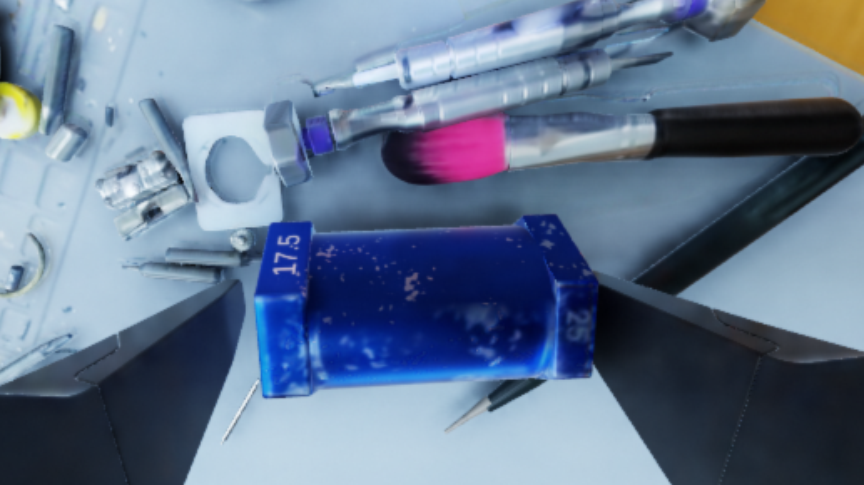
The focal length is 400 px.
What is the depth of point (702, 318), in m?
0.07
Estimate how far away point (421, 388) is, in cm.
12.9
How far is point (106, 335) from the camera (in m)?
0.12
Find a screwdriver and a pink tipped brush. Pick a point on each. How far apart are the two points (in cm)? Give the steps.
Screwdriver: pixel (712, 9), depth ≈ 10.1 cm
Pink tipped brush: pixel (691, 124), depth ≈ 10.4 cm
Gap in the image plane ≈ 2.9 cm
Depth gap = 10.4 - 10.1 = 0.3 cm
Straight-line distance = √(gap in the image plane² + depth gap²) = √(2.9² + 0.3²) = 2.9 cm
